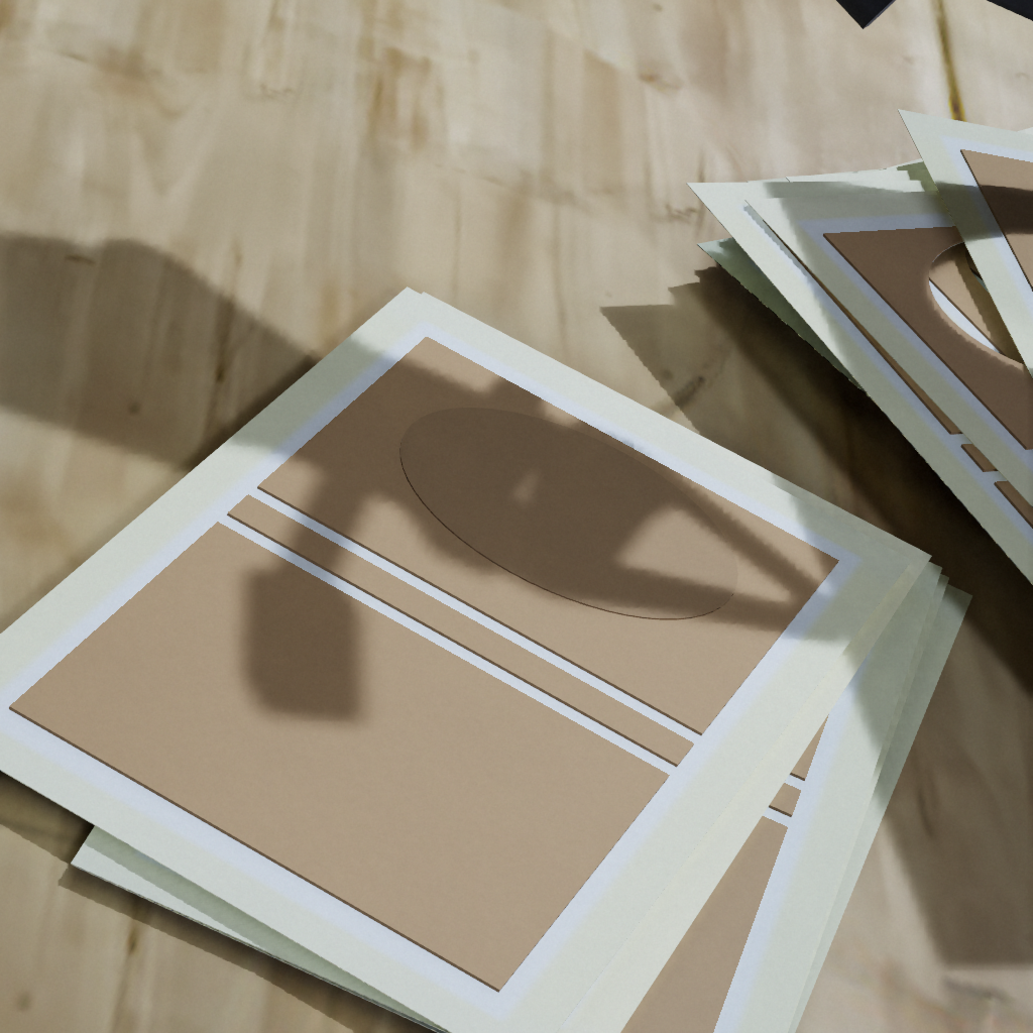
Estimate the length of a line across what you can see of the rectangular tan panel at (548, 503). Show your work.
Actual span ≈ 9.6 cm
Endpoints: (402, 436), (735, 590)
Span in the image = √((735 − 402)² + (590 − 436)²) = 367 px
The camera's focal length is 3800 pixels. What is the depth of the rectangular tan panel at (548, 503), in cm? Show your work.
Depth = focal length × actual span / span in the image = 3800 × 9.6 / 367 = 99.4 cm
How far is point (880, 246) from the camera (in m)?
1.102
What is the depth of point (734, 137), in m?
1.223
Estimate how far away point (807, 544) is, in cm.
102.3
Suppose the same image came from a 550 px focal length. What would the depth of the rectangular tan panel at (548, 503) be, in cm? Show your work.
Depth = focal length × actual span / span in the image = 550 × 9.6 / 367 = 14.4 cm
